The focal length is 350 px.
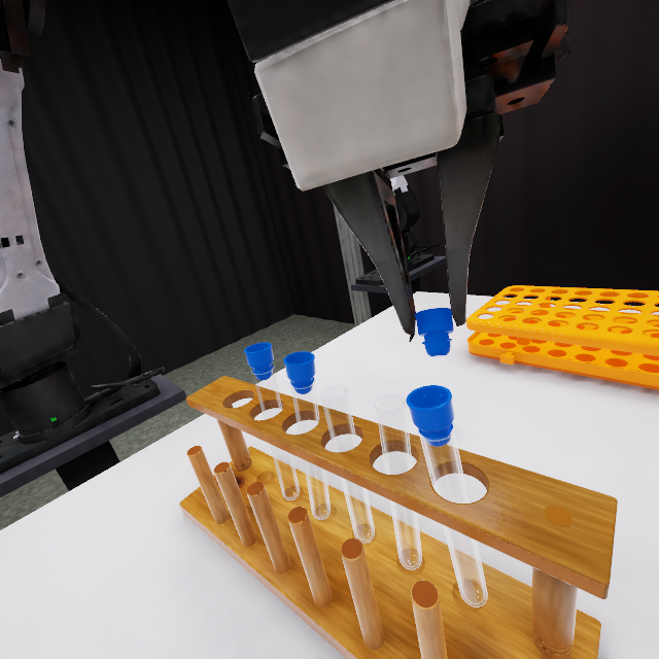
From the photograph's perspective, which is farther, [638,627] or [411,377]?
[411,377]

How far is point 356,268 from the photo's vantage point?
5.063 ft

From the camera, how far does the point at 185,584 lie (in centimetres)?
20.9

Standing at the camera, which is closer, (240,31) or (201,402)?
(240,31)

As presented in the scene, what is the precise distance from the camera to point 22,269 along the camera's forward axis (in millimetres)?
290

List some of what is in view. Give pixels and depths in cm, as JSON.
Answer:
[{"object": "clear test tube", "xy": [340, 411], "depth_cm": 16.6}, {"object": "orange plastic test tube rack", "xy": [590, 336], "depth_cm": 29.6}]

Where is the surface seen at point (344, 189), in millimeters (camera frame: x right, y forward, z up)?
(5, 127, 50)

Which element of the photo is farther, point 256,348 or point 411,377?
point 411,377

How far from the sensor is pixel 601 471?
0.736 ft

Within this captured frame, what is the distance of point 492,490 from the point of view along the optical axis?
0.132m

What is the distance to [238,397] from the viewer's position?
0.246m

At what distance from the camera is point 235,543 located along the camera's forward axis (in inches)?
8.42

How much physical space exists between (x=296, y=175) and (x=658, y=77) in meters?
1.419

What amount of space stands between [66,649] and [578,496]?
0.863ft

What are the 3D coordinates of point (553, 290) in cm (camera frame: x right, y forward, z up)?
(25.8, 40.4, 4.5)

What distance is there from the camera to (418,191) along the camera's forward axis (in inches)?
61.64

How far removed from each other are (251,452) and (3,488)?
0.762ft

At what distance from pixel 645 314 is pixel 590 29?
1187mm
